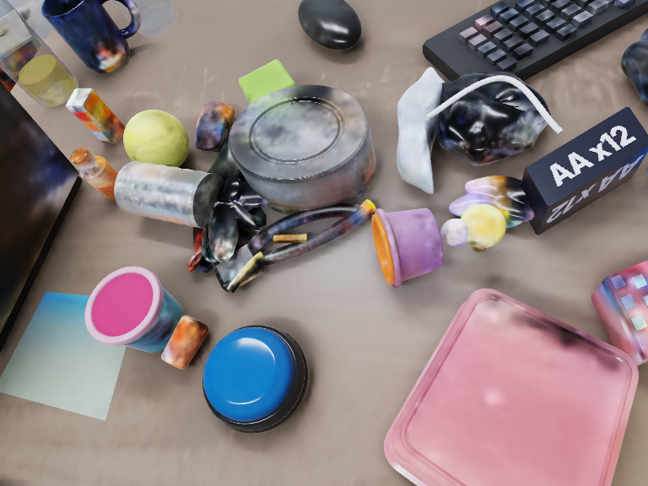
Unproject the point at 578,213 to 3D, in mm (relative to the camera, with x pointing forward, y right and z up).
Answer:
(396, 221, 25)

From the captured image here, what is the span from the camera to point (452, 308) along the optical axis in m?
0.383

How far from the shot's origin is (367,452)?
0.346 m

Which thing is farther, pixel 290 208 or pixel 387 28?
pixel 387 28

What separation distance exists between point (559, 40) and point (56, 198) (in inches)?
22.10

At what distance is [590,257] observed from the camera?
37.7 cm

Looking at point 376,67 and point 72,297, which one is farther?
point 376,67

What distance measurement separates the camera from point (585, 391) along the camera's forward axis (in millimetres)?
280

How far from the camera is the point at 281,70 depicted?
1.588 feet

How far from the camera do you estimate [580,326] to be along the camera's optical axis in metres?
0.354

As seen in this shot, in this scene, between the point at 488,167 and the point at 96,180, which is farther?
the point at 96,180

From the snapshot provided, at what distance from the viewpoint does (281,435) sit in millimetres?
366

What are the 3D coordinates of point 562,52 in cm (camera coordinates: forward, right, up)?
(46.8, 24.4, 19.5)

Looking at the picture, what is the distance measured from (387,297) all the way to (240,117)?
226 mm

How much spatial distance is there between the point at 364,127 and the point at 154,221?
0.827 feet

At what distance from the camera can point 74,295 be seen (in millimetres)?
477

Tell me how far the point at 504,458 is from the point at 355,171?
10.01 inches
